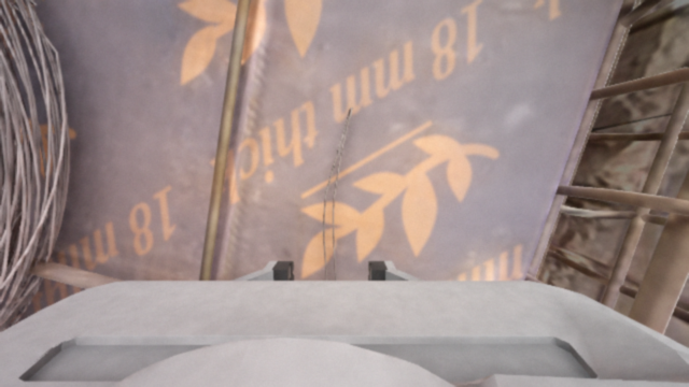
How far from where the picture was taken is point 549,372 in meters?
0.063

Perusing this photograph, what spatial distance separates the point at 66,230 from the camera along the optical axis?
0.669ft

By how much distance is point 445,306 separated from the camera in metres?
0.088

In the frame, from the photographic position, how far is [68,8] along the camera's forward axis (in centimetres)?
18.7

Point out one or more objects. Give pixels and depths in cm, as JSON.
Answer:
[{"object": "wire coil", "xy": [19, 169], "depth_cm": 15.7}]

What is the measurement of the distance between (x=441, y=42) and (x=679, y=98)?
30.9cm

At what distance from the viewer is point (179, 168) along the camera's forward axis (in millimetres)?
198

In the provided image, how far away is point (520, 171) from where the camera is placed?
19.3 cm

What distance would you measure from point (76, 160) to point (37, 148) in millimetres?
35

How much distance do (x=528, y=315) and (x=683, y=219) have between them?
0.171m

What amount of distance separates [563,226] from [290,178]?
46.6cm

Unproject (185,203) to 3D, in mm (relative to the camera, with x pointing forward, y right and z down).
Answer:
(200, -127, 8)

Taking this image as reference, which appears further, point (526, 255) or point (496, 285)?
point (526, 255)

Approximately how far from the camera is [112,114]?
19.4 cm

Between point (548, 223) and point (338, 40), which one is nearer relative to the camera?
point (338, 40)

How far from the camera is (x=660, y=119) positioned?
0.322 meters

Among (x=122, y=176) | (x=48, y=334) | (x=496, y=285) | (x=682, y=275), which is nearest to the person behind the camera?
(x=48, y=334)

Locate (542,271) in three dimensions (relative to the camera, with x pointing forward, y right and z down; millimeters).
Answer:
(435, 344, 136)
